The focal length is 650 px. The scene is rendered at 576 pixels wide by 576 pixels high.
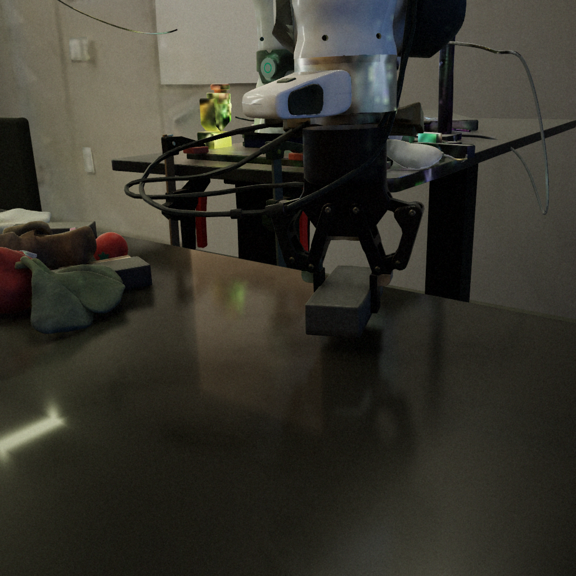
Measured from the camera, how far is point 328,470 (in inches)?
16.18

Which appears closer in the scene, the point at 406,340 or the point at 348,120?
the point at 348,120

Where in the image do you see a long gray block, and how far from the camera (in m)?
(327, 316), 0.565 m

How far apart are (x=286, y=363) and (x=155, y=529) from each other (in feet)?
0.741

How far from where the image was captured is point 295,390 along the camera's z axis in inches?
20.38

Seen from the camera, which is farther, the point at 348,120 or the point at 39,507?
the point at 348,120

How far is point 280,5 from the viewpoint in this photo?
573 mm

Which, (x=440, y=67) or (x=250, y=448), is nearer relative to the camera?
(x=250, y=448)

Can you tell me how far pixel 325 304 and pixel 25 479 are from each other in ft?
0.893

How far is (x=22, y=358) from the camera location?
1.954 ft

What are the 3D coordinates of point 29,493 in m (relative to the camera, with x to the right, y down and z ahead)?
(-0.158, 0.126, 0.399)

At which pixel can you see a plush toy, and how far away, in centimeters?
(89, 293), 69.3 centimeters

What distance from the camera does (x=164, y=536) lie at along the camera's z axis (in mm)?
357

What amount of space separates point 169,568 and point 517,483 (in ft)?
0.686

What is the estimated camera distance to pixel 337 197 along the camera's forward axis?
0.584 meters

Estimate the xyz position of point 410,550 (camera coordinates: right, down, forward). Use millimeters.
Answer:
(64, 137, 340)

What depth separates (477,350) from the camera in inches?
22.81

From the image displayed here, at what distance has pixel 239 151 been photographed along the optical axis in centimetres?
117.1

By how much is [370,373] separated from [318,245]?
130mm
